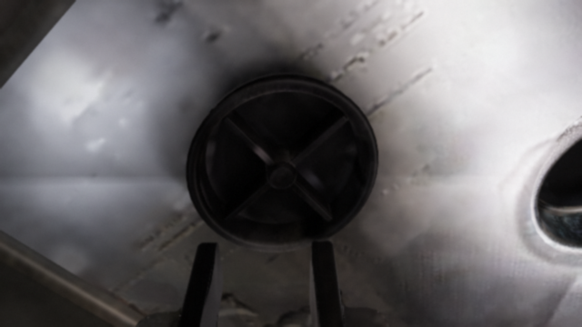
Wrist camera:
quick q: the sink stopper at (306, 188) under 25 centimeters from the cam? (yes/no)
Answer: Yes.
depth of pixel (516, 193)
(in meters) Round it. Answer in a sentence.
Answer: Pixel (516, 193) has a depth from the camera of 0.24 meters.
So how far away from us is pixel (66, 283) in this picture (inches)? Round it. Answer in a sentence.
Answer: Looking through the camera, pixel (66, 283) is about 10 inches away.
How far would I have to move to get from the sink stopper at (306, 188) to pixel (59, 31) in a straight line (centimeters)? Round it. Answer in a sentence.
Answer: The distance of the sink stopper at (306, 188) from pixel (59, 31) is about 12 centimeters.
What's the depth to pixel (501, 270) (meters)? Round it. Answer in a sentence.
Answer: In camera coordinates, pixel (501, 270) has a depth of 0.27 meters.
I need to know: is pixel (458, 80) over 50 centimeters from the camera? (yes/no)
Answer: No.
